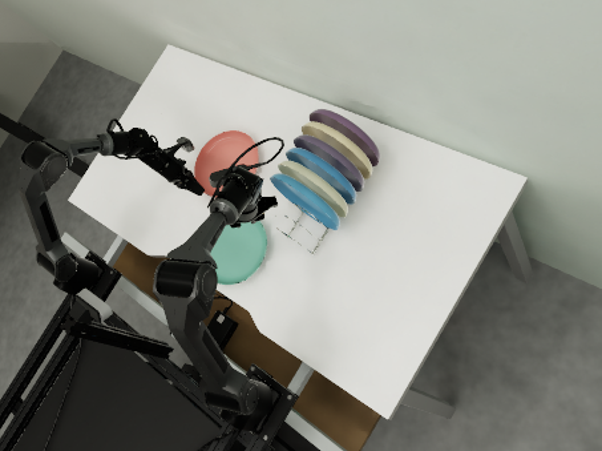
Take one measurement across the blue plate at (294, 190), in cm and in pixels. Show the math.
Real size ≈ 18.7 cm
Opposite edges: (273, 174), (338, 226)
Size in the image = √((338 − 273)² + (226 − 174)²) = 83 px
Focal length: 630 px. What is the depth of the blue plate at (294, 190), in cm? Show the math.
Depth = focal length × real size ÷ size in the image = 630 × 18.7 ÷ 83 = 141.9 cm
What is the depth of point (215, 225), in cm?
112.2
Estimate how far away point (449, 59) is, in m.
1.048
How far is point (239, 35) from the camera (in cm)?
154.5
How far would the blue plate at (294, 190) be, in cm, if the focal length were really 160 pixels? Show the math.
Depth = focal length × real size ÷ size in the image = 160 × 18.7 ÷ 83 = 36.0 cm
